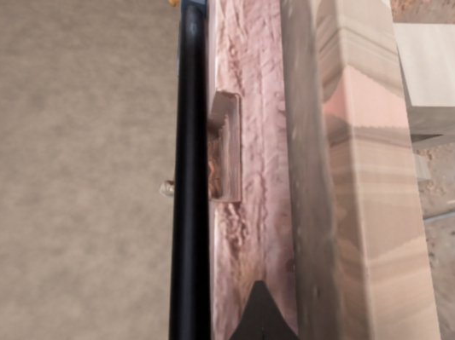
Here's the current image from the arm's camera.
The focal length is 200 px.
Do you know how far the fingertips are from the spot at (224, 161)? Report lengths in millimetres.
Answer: Roughly 99 mm.
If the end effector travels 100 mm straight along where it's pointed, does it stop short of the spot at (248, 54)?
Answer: No.
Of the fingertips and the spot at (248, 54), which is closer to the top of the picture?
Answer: The spot at (248, 54) is nearer the top of the picture than the fingertips.
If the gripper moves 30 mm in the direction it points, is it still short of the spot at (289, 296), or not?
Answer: No.
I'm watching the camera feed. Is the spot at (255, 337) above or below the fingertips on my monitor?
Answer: The spot at (255, 337) appears below the fingertips in the photo.
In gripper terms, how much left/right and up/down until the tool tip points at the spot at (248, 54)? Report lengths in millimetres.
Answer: The offset is 5 mm to the left and 122 mm up.
